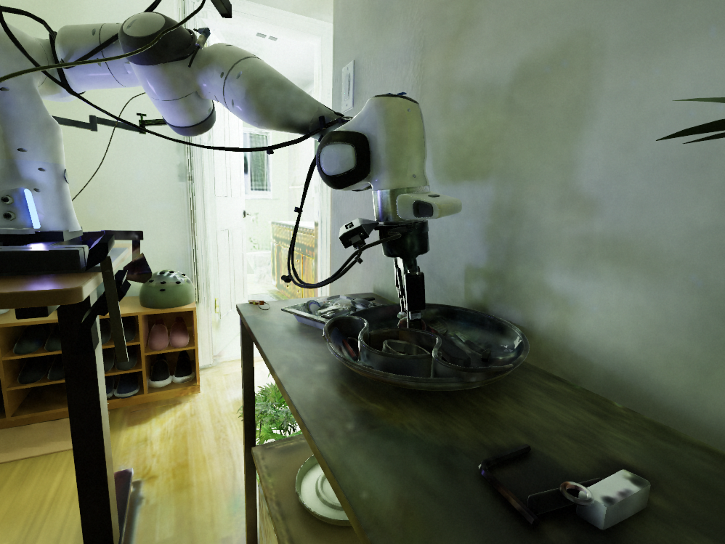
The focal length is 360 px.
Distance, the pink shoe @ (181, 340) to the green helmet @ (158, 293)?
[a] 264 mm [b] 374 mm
a
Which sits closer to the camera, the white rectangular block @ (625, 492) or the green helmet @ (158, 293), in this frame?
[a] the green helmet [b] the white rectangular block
b
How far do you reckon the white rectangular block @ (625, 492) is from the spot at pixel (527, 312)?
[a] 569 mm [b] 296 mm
b
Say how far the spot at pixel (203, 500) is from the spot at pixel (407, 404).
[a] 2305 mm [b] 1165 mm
b
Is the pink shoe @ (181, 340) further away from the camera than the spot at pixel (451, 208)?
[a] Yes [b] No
a
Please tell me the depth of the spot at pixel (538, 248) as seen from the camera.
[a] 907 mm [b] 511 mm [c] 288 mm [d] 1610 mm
b
